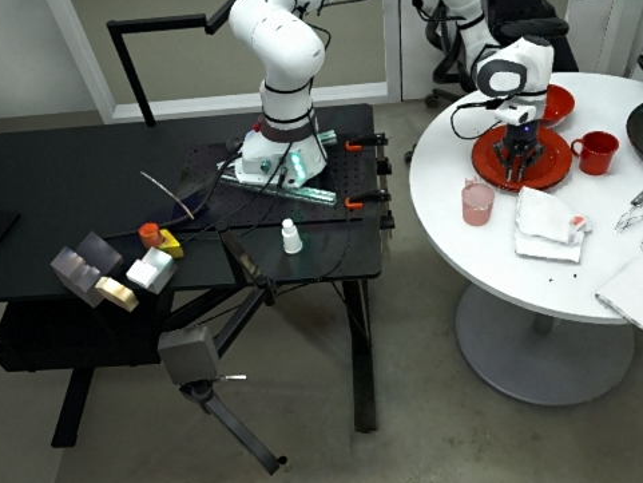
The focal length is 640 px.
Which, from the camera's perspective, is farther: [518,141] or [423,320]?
[423,320]

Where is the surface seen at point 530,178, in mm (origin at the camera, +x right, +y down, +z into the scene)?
(546, -164, 1660)

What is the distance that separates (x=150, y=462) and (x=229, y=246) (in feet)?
3.71

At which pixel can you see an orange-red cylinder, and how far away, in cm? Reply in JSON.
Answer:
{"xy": [154, 234], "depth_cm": 140.7}

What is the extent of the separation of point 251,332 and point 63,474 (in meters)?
0.76

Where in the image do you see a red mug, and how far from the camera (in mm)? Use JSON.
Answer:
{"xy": [599, 159], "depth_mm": 1607}

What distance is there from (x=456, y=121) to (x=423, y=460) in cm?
103.7

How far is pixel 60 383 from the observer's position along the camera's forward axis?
229.7 cm

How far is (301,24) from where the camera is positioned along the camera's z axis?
1246mm

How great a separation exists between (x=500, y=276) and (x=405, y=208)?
1.22 metres

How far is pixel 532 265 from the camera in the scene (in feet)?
4.87

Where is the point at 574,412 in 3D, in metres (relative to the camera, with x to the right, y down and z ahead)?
(0.805, 0.545, 1.991)

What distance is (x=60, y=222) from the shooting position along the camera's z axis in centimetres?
159.6

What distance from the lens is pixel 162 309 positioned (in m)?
1.88

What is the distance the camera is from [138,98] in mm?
1736

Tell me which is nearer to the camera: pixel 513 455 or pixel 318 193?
pixel 318 193

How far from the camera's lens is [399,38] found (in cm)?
289.6

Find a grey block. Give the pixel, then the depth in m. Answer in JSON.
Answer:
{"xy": [84, 261], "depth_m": 1.385}

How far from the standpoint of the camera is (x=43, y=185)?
1.70m

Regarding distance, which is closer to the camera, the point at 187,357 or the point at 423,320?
the point at 187,357
